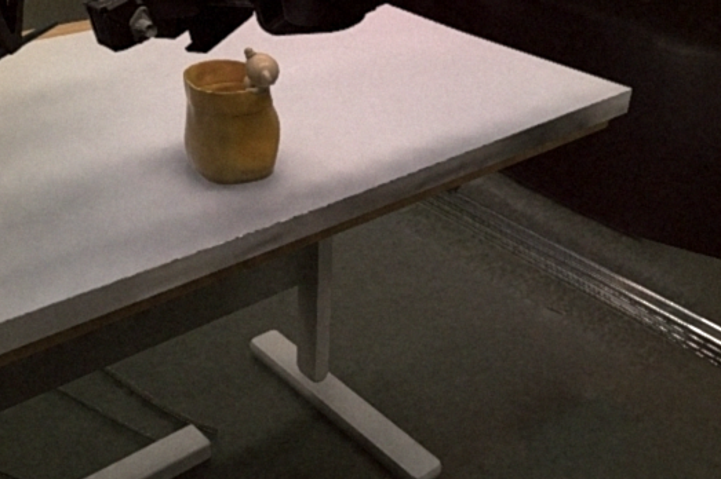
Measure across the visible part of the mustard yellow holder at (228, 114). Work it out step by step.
Real span ≈ 7.4 cm
Edges: (186, 115), (278, 115)
Span in the image = 278 - 186 = 92 px
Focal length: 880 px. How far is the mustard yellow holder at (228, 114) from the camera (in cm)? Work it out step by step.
Depth = focal length · real span / span in the image = 880 · 7.4 / 92 = 70.8 cm
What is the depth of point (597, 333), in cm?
171.8
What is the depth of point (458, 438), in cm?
145.3
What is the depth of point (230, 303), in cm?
133.2
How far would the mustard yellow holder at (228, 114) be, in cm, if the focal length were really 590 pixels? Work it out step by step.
Depth = focal length · real span / span in the image = 590 · 7.4 / 92 = 47.5 cm
